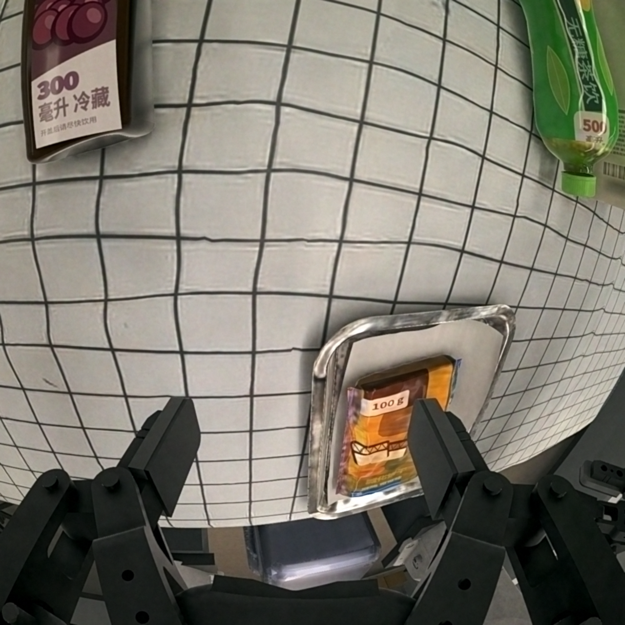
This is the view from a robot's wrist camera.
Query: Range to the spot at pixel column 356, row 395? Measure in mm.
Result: 221 mm
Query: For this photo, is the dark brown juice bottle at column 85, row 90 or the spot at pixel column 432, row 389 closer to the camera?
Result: The dark brown juice bottle at column 85, row 90
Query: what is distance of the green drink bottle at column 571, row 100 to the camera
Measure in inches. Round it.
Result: 5 in
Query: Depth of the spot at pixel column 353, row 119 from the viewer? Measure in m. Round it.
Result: 0.16 m
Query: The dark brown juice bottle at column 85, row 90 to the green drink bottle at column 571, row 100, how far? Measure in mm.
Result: 275 mm
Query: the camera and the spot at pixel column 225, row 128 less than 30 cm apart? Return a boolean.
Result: True
